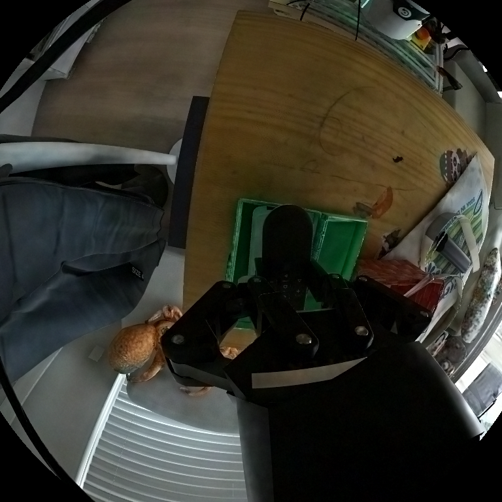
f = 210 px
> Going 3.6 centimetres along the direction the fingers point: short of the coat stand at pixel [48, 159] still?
yes
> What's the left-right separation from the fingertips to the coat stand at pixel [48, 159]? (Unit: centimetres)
That's 29.5 centimetres to the left.
